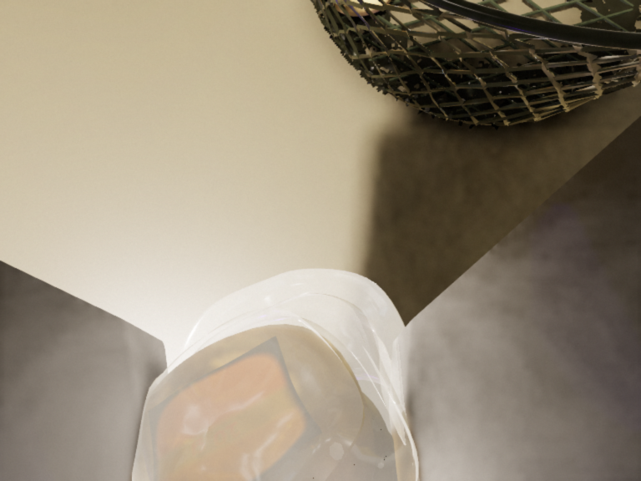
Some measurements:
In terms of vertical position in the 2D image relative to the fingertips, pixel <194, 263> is further up.
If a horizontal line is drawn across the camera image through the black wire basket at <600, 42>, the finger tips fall below it.
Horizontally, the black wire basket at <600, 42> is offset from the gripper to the right.
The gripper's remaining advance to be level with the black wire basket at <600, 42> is 46 mm.
